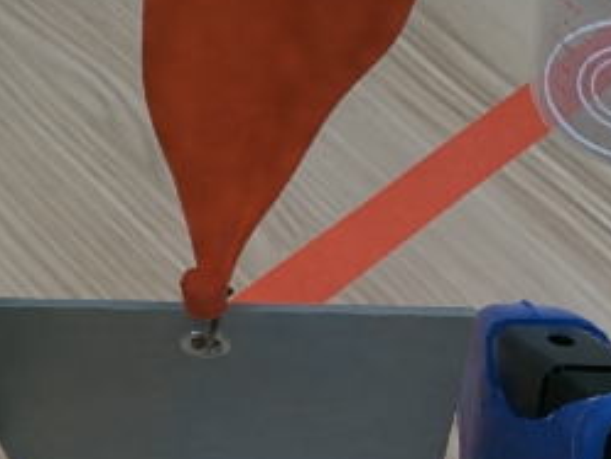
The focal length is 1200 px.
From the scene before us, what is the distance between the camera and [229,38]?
77mm

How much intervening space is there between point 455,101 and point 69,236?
5.39 inches

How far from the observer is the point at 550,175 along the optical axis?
0.396m

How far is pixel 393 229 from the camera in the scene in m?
0.383

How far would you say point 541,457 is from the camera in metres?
0.101

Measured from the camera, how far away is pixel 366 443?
0.372ft

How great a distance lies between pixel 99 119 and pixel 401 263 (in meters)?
0.113

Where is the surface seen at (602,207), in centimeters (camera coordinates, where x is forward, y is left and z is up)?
(38.9, -9.7, 0.7)

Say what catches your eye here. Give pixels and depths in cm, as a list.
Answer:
- orange tape (464, 163): 39.8 cm

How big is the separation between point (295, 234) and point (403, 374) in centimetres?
28.1

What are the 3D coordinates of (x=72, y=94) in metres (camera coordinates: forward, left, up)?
(0.412, 0.078, 0.045)

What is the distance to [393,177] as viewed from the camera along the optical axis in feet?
1.294

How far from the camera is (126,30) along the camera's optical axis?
0.429 metres

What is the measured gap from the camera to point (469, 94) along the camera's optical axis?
415 mm
